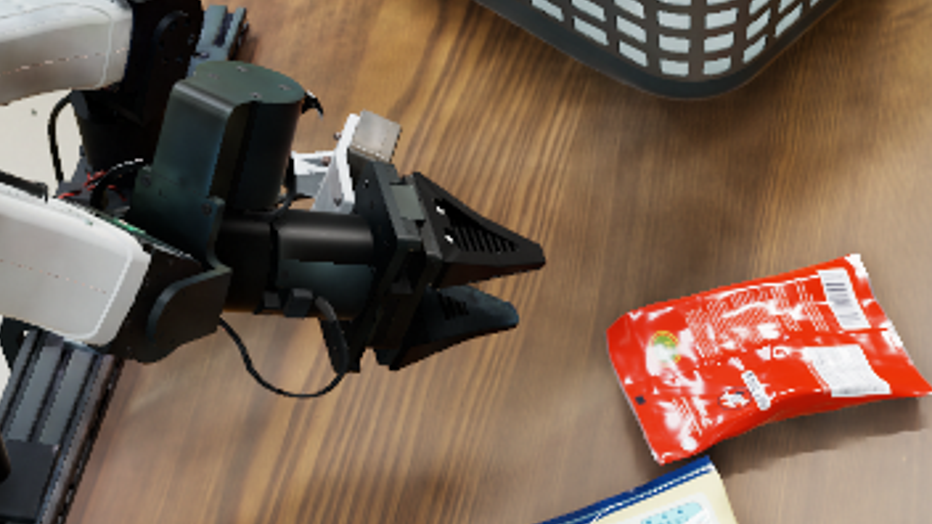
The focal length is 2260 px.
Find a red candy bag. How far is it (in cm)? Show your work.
Location: (811, 337)
Edges: (625, 392), (891, 323)
Apparent size = sqrt((891 - 625)**2 + (392 - 323)**2) = 275 px
True size ~ 15.6 cm
Depth = focal length * true size / apparent size = 2260 * 15.6 / 275 = 128.2 cm
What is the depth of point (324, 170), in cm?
125.2
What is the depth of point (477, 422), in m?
1.307
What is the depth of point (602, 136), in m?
1.433
